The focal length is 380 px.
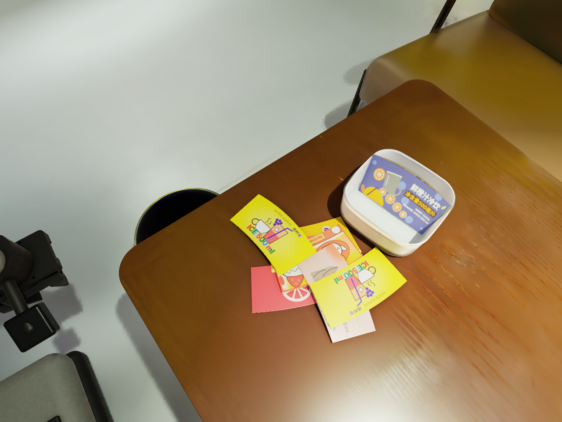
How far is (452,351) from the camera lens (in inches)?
17.62

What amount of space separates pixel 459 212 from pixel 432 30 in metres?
0.758

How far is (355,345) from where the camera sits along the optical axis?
44.7 centimetres

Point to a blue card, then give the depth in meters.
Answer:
[421, 199], 0.497 meters

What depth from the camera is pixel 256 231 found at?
508 millimetres

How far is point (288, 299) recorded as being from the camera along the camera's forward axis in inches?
18.44

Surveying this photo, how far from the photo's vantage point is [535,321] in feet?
1.536

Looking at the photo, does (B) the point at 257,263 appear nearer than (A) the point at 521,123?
Yes

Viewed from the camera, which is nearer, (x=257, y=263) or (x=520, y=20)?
(x=257, y=263)

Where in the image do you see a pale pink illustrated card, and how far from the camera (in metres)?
(322, 260), 0.487 metres

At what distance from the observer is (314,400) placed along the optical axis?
1.368 feet

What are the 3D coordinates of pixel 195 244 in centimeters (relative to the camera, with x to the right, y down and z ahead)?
(-11.4, 4.4, 50.3)

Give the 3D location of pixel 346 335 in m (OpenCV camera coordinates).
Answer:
(0.078, 0.148, 0.448)

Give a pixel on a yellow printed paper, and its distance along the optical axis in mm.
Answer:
[335,293], 464 mm

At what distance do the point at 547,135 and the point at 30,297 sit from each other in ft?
3.577

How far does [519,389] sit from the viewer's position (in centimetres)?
43.0

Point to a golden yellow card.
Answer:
(310, 231)

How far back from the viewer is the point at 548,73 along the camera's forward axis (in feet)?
3.315

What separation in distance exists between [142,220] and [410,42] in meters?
0.856

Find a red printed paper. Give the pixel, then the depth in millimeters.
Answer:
[262, 281], 479 millimeters

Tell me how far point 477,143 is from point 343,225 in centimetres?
27.6

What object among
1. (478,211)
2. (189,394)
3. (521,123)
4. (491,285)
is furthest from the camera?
(521,123)
